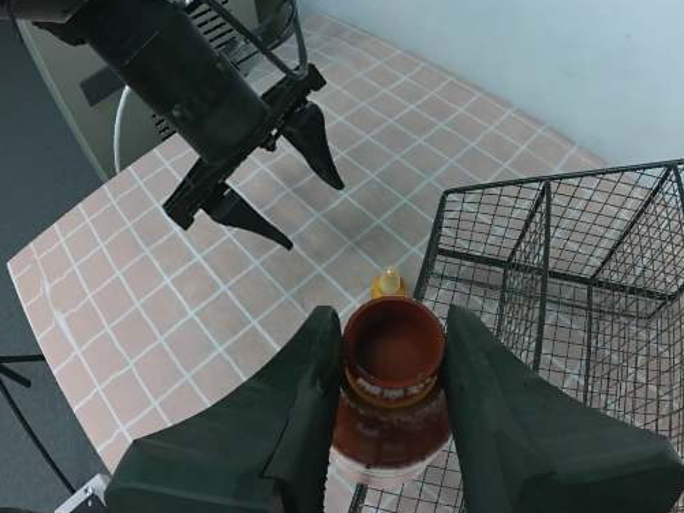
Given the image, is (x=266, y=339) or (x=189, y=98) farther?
(x=266, y=339)

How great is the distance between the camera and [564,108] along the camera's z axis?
0.477 m

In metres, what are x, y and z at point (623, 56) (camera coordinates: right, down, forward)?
(0.287, -0.201, 0.373)

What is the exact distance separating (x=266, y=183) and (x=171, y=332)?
0.615 feet

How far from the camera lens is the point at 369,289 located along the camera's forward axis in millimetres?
414

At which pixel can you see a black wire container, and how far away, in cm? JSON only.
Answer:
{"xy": [601, 284], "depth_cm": 34.7}

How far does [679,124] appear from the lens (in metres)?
0.370

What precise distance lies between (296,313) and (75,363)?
0.227 meters

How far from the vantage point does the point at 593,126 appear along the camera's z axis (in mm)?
461

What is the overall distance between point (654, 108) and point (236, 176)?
464 mm

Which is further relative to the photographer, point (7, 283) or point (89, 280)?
point (7, 283)

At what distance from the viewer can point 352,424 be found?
0.129m

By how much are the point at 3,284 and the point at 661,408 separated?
1.794 meters

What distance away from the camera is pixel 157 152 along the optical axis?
1.734 feet

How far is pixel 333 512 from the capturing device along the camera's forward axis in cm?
31.5

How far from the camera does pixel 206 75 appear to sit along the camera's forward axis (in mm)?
247

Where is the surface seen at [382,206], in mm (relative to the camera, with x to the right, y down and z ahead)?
(42, -51, 463)

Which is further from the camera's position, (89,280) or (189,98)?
(89,280)
